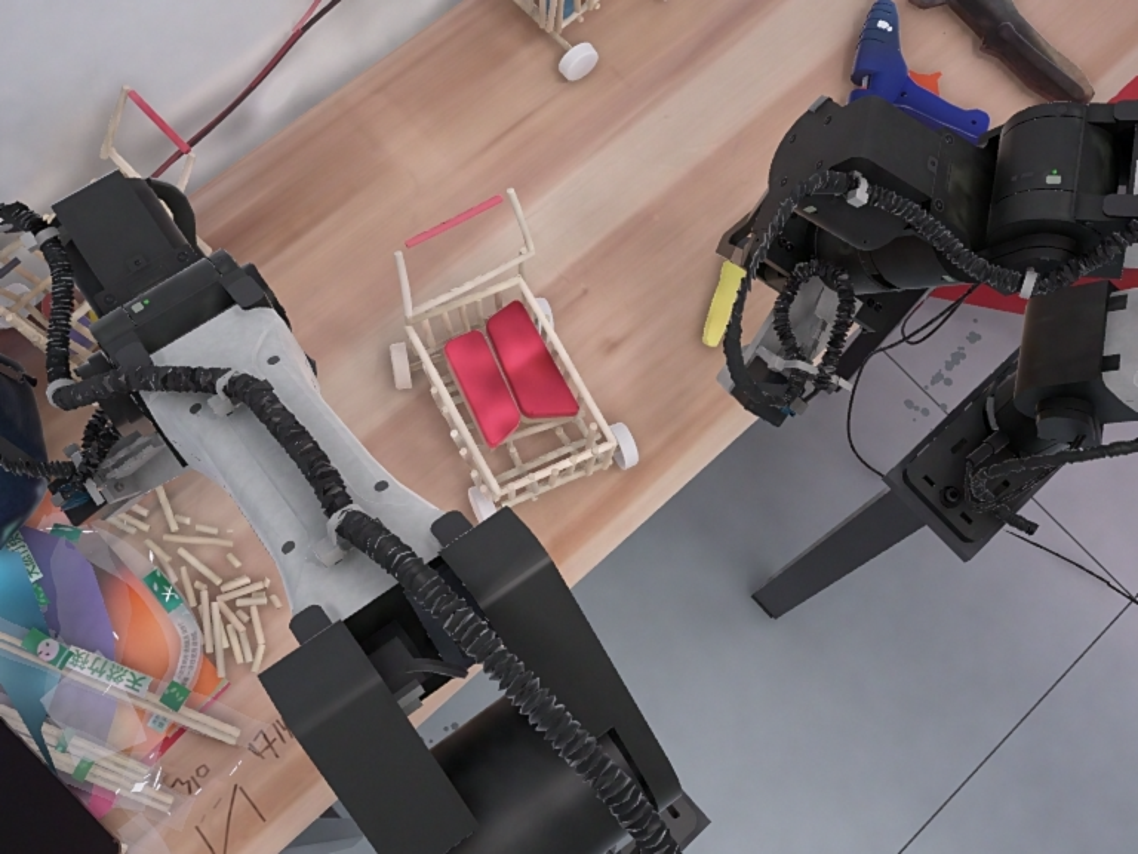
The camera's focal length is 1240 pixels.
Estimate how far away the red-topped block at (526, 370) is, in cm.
80.3
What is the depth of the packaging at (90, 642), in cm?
76.6
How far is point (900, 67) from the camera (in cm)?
94.0
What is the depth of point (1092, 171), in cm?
58.5
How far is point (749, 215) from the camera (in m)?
0.798
